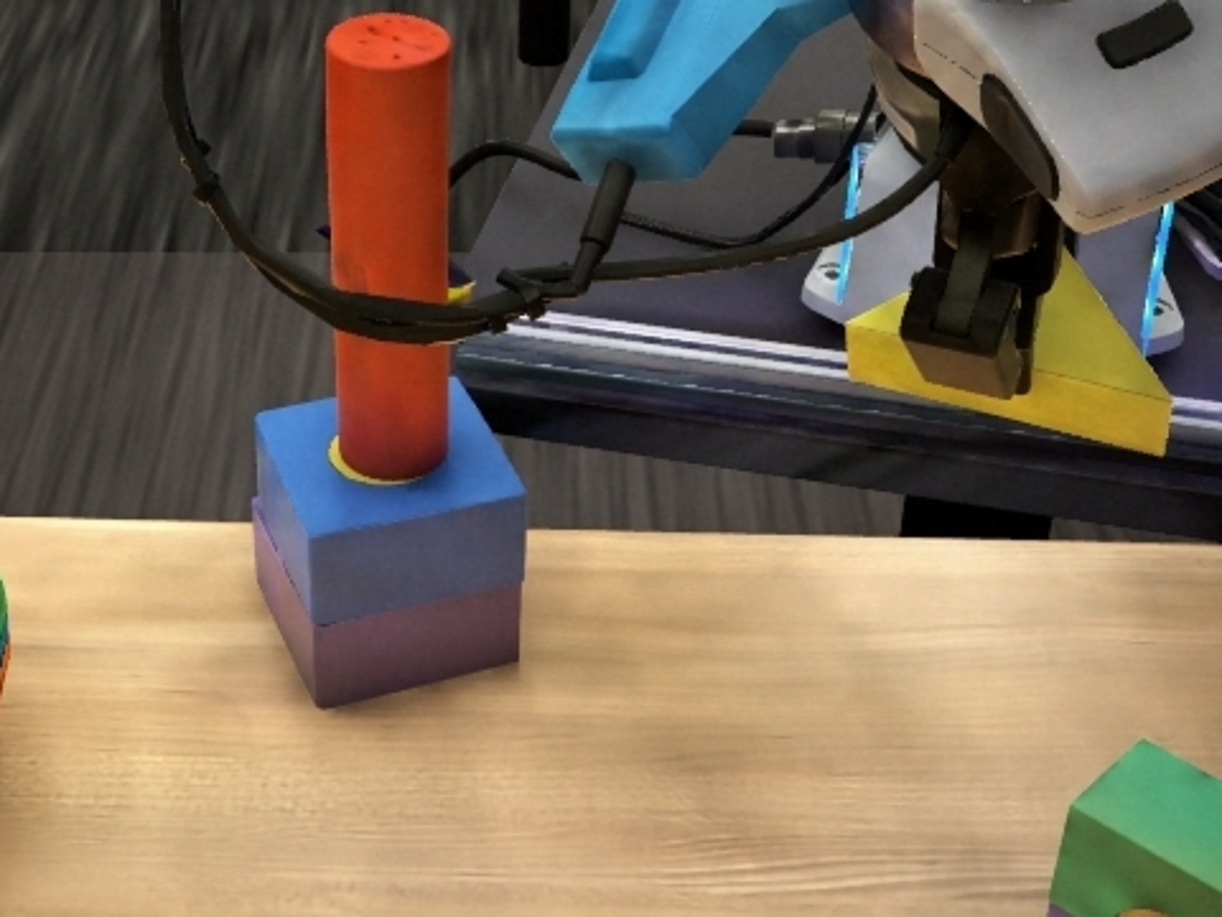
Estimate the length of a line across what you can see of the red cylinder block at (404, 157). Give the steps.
Actual size ~ 3.6 cm
Opposite edges: (329, 157), (447, 157)
Size in the image = 447 - 329 = 118 px
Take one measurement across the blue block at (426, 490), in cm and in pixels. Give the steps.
Actual size ~ 8.9 cm
Opposite edges: (267, 523), (516, 473)
Size in the image = sqrt((516 - 267)**2 + (523 - 473)**2) = 254 px
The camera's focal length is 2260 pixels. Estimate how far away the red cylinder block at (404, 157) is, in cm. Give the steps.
Distance = focal length * actual size / size in the image = 2260 * 3.6 / 118 = 68.9 cm
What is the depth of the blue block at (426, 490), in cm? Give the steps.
Distance = focal length * actual size / size in the image = 2260 * 8.9 / 254 = 79.2 cm
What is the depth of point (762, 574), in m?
0.82
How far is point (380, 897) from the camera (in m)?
0.70
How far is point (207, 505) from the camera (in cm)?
251.8
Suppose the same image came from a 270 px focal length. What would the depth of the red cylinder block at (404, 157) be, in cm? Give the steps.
Distance = focal length * actual size / size in the image = 270 * 3.6 / 118 = 8.2 cm
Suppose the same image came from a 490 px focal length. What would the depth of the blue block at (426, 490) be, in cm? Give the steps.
Distance = focal length * actual size / size in the image = 490 * 8.9 / 254 = 17.2 cm
